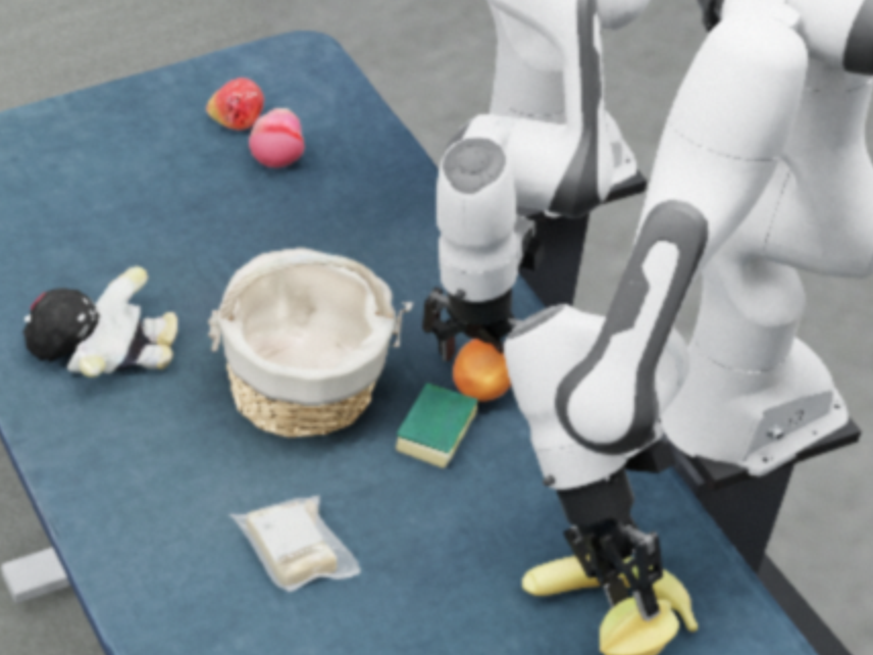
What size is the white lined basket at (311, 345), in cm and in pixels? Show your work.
True size ≈ 20.5 cm
Opposite edges: (222, 298), (376, 381)
Size in pixels = √((376 − 222)² + (381 − 298)²) = 175 px
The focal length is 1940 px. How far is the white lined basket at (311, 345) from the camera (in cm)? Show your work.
Depth = focal length × true size / size in pixels = 1940 × 20.5 / 175 = 227.3 cm
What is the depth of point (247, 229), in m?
2.592
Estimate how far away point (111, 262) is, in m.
2.557
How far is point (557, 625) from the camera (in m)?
2.170
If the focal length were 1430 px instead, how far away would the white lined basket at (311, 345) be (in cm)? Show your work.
Depth = focal length × true size / size in pixels = 1430 × 20.5 / 175 = 167.5 cm
